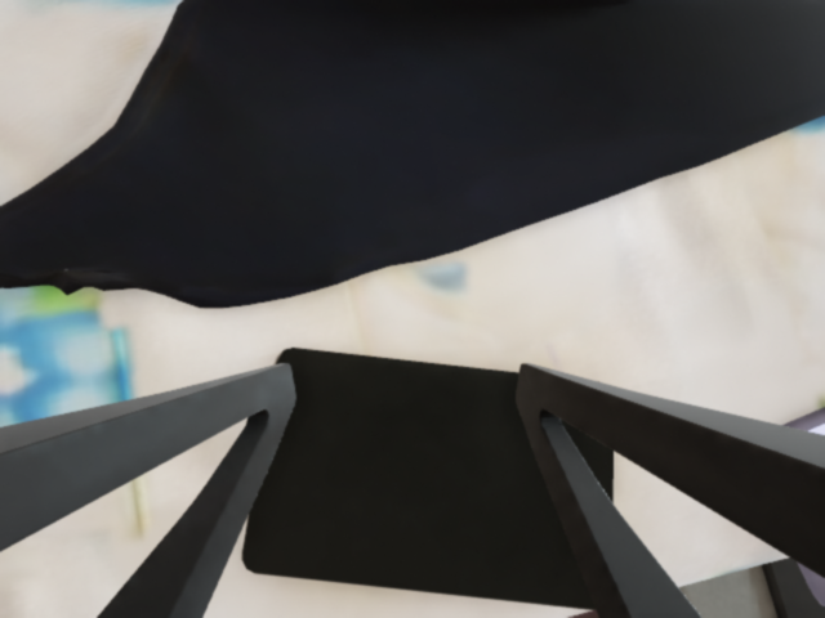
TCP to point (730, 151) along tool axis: 0.066 m
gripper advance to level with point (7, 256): 0.038 m
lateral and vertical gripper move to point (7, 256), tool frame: left: 0.170 m; up: 0.036 m
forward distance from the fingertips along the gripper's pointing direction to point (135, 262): 0.038 m
